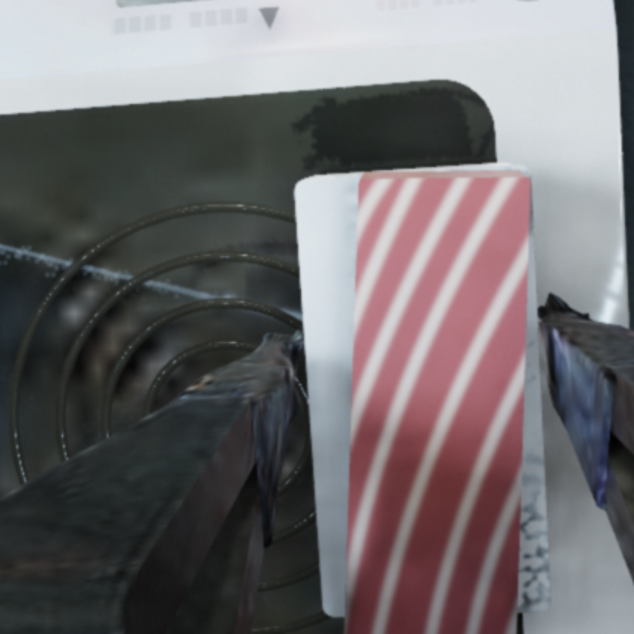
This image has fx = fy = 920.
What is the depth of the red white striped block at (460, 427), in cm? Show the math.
Physical size ≈ 2.4 cm
Edge pixels: (350, 424), (522, 429)
Size in pixels = sqrt((522 - 350)^2 + (429 - 424)^2) = 172 px
Depth = focal length * physical size / size in pixels = 920 * 2.4 / 172 = 12.8 cm
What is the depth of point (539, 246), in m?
0.171
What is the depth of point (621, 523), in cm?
12.2
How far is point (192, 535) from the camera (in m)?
0.092
